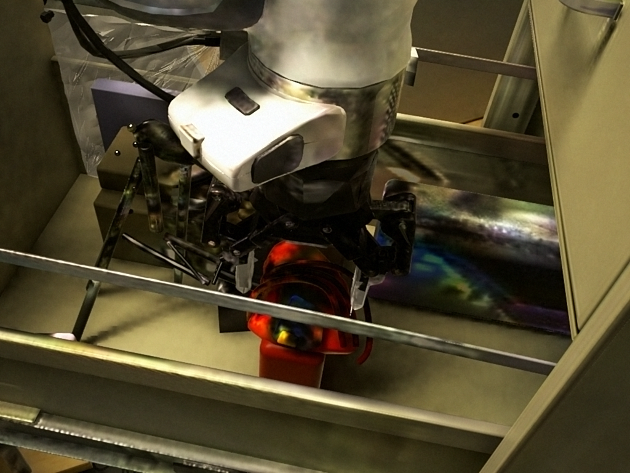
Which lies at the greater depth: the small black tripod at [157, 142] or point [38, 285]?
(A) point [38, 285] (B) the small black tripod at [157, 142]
A
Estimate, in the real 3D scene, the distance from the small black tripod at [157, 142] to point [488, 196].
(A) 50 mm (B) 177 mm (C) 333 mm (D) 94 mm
C
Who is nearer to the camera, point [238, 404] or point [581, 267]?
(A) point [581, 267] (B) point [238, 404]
A
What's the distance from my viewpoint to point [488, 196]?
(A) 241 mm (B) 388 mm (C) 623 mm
C
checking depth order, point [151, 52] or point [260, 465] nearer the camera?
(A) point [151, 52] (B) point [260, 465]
A
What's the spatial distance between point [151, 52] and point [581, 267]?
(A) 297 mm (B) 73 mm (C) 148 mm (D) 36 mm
A
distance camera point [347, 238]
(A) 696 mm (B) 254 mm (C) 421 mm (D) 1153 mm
C
